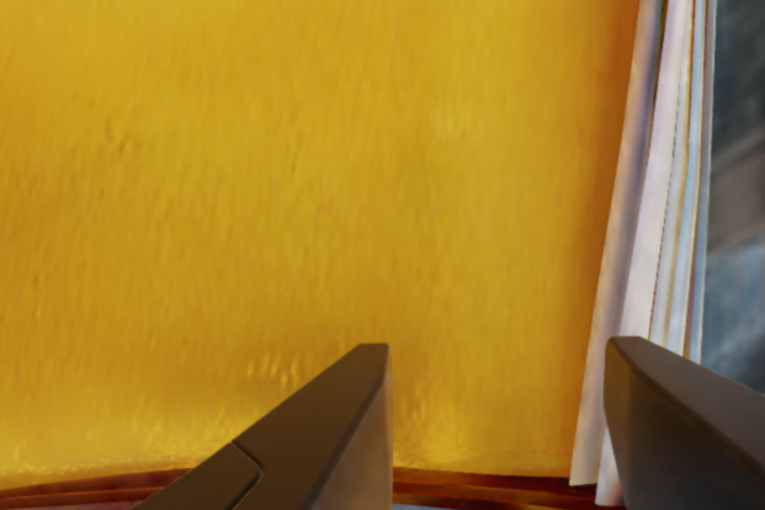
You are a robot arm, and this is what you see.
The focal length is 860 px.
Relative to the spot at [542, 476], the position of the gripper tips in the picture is higher.
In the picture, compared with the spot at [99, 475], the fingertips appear higher.
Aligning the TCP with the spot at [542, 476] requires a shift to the right.
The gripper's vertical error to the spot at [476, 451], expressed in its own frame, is 5 cm down.
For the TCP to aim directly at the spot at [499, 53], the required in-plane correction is 1 cm right and 3 cm up.
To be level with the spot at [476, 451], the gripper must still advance 6 cm.
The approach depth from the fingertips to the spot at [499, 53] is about 8 cm.
